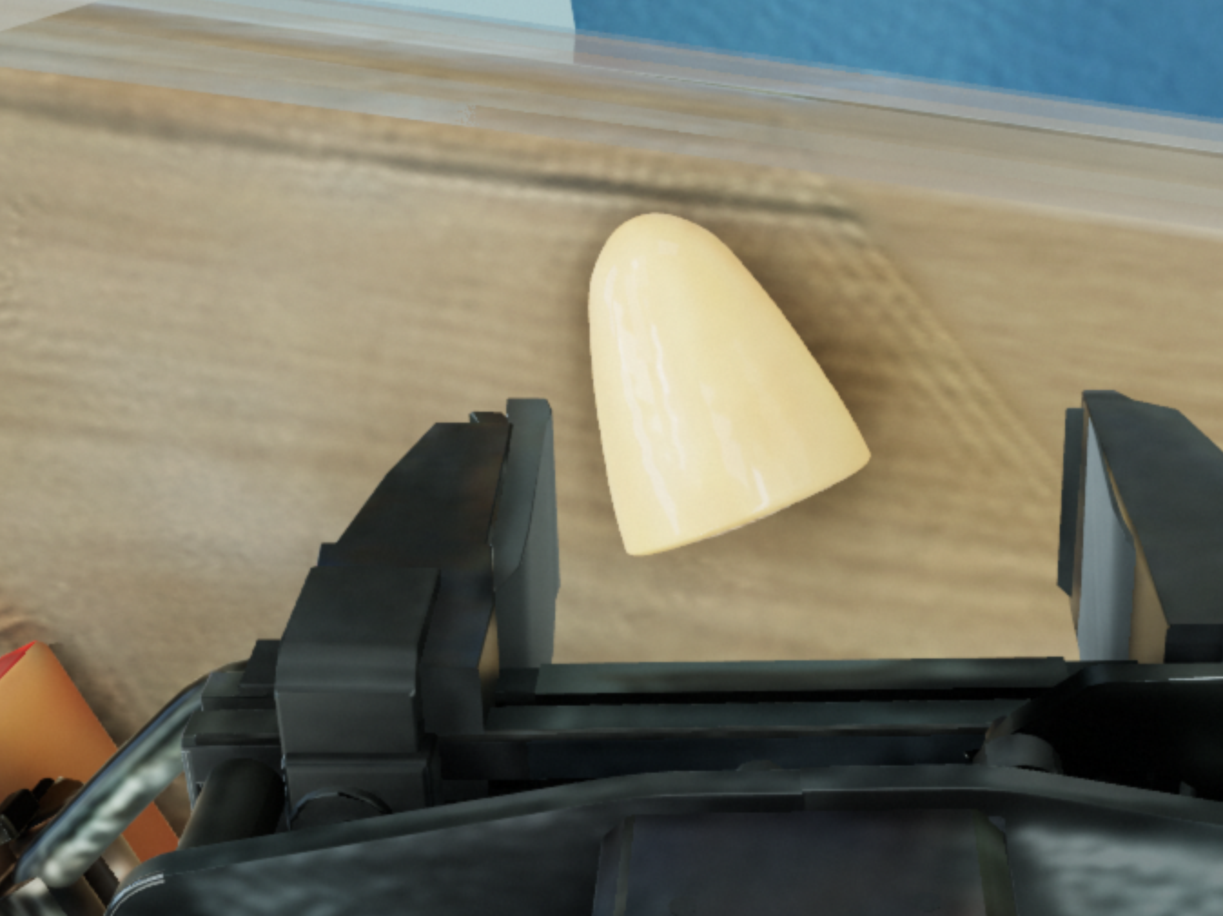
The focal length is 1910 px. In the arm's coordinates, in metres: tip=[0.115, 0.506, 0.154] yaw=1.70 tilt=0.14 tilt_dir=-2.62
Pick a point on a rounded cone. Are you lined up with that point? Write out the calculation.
Rounded cone: at (732, 425)
Spot straight below the gripper: (840, 276)
Gap right in the picture ≈ -0.014 m
Gap up in the picture ≈ -0.011 m
Picture right, in the arm's axes = (cos(yaw), sin(yaw)) = (cos(1.70), sin(1.70)) = (-0.129, 0.992)
Picture up, in the arm's axes = (-sin(yaw), cos(yaw)) = (-0.992, -0.129)
Move = gap right * picture right + gap up * picture up = -0.014 * (-0.129, 0.992) + (-0.011) * (-0.992, -0.129) = (0.013, -0.012) m
Target = tip + move = (0.115, 0.506) + (0.013, -0.012) = (0.128, 0.494) m
Distance to move = sqrt(0.013^2 + (-0.012)^2) = 0.018 m
Lined up (within 0.02 m)? 0.018 < 0.02, so yes
